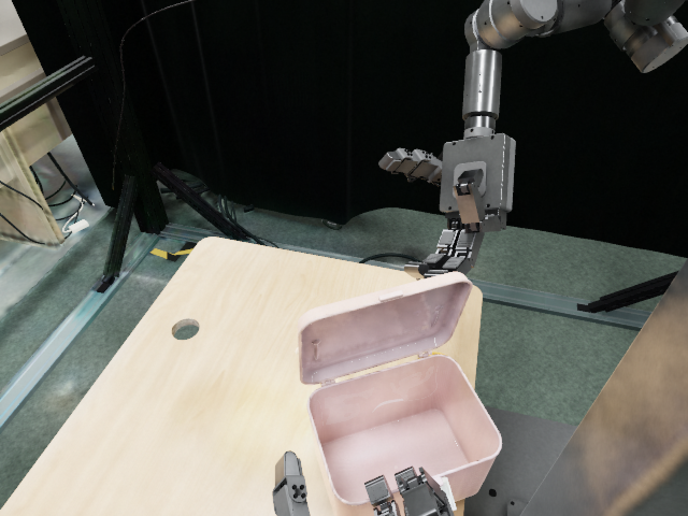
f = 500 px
Report the depth value at the surface at (122,144). (in cm) Round it. Say it as you would aloud.
Answer:
One hundred sixty-six centimetres.
Which is further into the scene, the surface at (471,489) or the surface at (638,61)?
Answer:
The surface at (638,61).
please estimate depth for the surface at (320,39)
(in cm) Round it. Say it as you would aloud.
Answer:
One hundred fifty-six centimetres.
Estimate the camera's range to the surface at (570,198). (in cm) Round it. Say it as you would aloud.
Answer:
One hundred eighty-three centimetres.
What distance separates the surface at (461,100) from the surface at (638,61) (cm)? Round it. Say it as you would aloud.
Answer:
Ninety-three centimetres.
At what distance from the camera does the surface at (461,100) appear (cm)? Round it. Say it as you would aloud.
Answer:
One hundred sixty-six centimetres.
How far away does the surface at (433,176) sit from the point where this was shot (cm)? Round it. Say it as you would aloud.
Answer:
Seventy-three centimetres.
